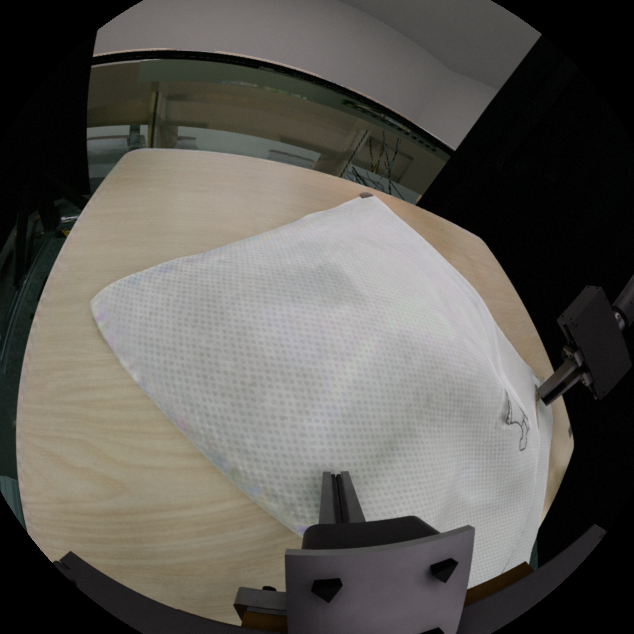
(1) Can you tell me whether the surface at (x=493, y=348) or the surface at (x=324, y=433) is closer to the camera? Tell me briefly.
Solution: The surface at (x=324, y=433) is closest.
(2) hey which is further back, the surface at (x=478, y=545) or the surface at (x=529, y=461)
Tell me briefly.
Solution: The surface at (x=529, y=461) is further.
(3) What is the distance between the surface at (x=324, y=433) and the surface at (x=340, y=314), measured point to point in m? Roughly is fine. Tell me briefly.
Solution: Straight line: 0.07 m.
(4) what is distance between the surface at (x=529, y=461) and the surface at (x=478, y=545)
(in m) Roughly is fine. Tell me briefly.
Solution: I get 0.09 m.
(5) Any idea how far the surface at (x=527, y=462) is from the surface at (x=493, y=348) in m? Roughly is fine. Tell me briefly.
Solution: approx 0.13 m
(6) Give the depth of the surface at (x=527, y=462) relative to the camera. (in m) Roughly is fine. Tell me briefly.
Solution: Its depth is about 0.15 m.
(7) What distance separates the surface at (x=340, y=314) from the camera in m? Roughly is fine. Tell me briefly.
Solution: I'd estimate 0.16 m.
